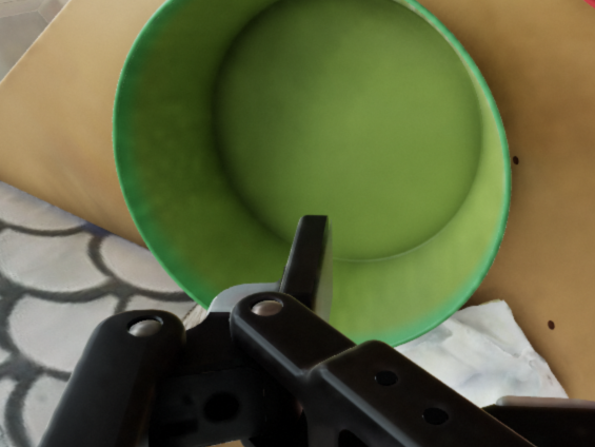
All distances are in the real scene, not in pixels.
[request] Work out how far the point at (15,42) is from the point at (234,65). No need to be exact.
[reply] They're about 40 centimetres apart.
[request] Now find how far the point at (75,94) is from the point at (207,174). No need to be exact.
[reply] Estimated: 6 centimetres.
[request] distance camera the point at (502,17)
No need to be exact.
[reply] 20 centimetres, roughly.
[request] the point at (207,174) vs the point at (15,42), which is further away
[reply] The point at (15,42), by depth.
